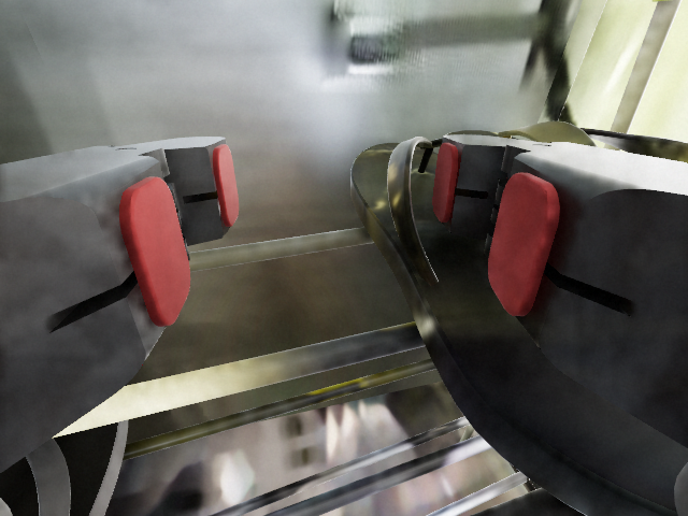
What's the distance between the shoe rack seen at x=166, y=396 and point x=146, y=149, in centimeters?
8.6
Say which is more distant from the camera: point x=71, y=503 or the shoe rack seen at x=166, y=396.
point x=71, y=503
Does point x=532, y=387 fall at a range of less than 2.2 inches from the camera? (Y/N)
N
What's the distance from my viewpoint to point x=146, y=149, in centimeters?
9.8
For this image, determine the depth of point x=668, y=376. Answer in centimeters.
5.4
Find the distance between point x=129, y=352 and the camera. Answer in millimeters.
65
